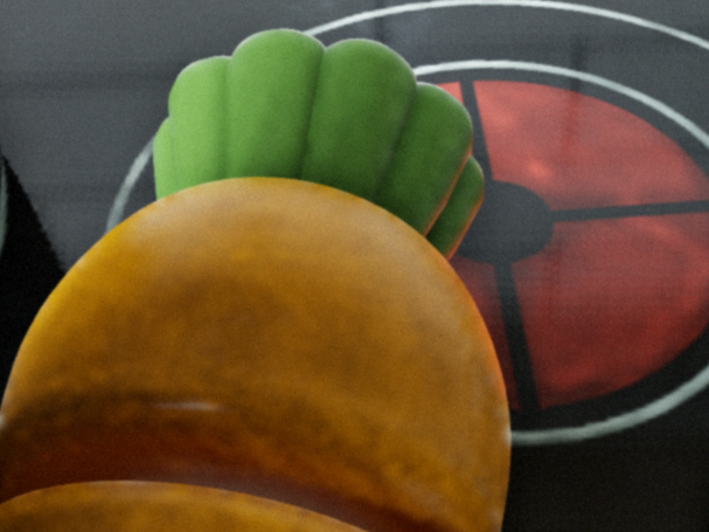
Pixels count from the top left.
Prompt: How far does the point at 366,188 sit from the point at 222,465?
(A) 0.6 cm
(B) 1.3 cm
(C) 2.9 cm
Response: (C)

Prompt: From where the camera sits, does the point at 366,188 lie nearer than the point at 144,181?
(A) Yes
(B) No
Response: (A)

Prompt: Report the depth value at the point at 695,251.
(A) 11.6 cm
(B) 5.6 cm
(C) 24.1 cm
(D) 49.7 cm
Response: (A)

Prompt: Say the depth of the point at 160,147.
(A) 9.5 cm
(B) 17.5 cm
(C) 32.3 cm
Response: (A)

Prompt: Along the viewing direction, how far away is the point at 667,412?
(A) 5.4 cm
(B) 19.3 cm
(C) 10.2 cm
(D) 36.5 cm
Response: (C)

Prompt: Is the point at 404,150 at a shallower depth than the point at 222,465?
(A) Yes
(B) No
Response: (B)

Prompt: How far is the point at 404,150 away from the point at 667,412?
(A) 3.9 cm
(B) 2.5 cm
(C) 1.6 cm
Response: (A)

